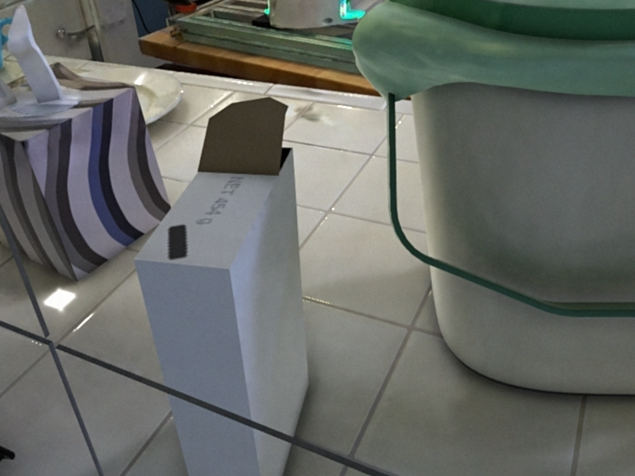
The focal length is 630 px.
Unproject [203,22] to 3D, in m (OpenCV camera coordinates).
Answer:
(-0.200, -0.378, 1.079)

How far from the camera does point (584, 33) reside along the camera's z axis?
23.6 centimetres

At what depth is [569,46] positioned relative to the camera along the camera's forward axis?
0.236m

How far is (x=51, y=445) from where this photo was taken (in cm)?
37.3

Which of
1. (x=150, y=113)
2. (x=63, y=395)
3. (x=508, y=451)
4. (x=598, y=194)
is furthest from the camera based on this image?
(x=150, y=113)

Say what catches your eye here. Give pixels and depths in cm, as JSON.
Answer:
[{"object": "sugar carton", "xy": [247, 231], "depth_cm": 24.8}]

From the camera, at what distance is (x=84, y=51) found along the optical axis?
246.0cm

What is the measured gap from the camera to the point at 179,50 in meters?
1.091

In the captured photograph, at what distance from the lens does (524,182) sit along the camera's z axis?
0.977ft

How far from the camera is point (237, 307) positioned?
243mm

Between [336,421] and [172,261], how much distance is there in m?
0.188

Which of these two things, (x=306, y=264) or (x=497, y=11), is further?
(x=306, y=264)

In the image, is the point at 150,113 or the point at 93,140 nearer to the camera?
the point at 93,140

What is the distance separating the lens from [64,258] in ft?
1.593

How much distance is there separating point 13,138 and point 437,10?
0.986 feet

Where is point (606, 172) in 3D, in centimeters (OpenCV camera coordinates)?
(12.7, -2.9, 28.3)

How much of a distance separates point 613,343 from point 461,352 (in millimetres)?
88

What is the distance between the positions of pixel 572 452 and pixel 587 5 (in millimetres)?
242
